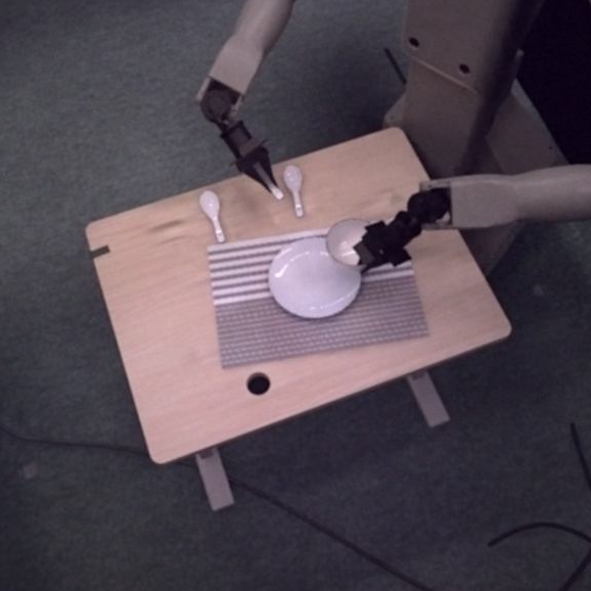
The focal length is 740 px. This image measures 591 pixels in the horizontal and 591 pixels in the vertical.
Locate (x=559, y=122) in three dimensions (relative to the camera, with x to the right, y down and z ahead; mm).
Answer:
(811, -532, 2252)

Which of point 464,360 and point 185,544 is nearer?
point 185,544

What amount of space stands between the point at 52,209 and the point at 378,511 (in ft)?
4.73

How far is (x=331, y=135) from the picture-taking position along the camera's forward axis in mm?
2592

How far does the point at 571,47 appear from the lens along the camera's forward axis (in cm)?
208.8

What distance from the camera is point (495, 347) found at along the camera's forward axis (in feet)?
7.30

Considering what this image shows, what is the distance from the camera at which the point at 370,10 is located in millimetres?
2853

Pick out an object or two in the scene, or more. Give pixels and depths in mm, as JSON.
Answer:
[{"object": "white ceramic spoon", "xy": [293, 180], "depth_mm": 1754}, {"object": "white plate", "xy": [312, 269], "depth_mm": 1642}]

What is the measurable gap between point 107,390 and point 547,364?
131.3 cm

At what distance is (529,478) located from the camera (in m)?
2.05

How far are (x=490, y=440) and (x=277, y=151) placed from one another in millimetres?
1197

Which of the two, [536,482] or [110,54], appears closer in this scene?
[536,482]

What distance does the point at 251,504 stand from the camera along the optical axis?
6.689 ft

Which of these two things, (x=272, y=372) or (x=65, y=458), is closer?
(x=272, y=372)

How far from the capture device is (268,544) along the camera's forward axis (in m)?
1.99

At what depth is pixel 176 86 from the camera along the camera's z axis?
2707 millimetres

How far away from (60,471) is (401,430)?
974 mm

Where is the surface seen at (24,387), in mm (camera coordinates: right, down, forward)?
(-808, 273, 2207)
